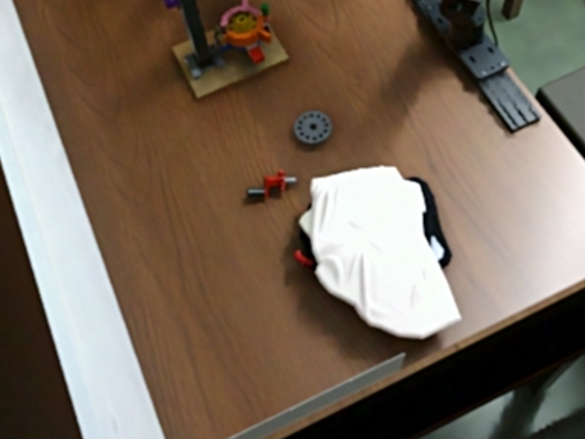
> How far off is the black post at x=189, y=19 from whoever took this picture? No need to be exact.
around 4 feet
> Give the depth of the disc at x=310, y=127 relative to the camera. No need to be exact.
around 5 feet
> depth of the white clothes at x=380, y=214
No need to be exact.
around 4 feet
> Measure the straight-line distance from the spot at x=439, y=92 to the white clothes at x=380, y=214. No need to be exact.
around 1 foot
> Quick one: the spot at x=188, y=235 nearer the lens than the spot at x=258, y=3?
yes
> Quick one: the spot at x=220, y=194 nearer the lens than the spot at x=489, y=349?
no
> How far is the spot at x=439, y=92 from me, looking through this camera? No need to be exact.
around 5 feet
> How much distance separates the camera from the spot at x=207, y=189? No need to be exact.
around 4 feet
